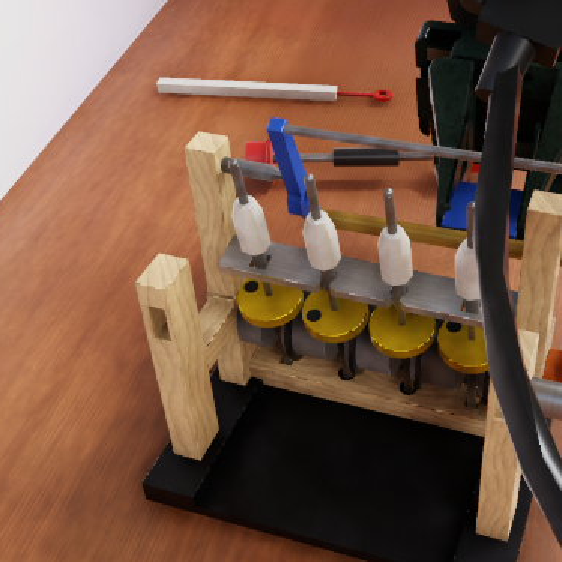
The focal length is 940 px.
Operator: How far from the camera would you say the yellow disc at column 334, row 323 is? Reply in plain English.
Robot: 42.2 cm.
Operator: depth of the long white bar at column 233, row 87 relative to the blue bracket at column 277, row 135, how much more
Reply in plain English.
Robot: Close to 37.8 cm.
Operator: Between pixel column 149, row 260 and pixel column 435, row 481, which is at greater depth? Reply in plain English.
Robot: The more distant is pixel column 149, row 260.
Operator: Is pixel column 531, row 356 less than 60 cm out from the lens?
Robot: yes
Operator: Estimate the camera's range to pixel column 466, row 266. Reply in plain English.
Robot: I'd say 35.9 cm.
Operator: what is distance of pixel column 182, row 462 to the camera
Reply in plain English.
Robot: Pixel column 182, row 462 sits about 45.1 cm away.
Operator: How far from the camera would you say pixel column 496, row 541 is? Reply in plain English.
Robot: The camera is 40.0 cm from pixel column 496, row 541.
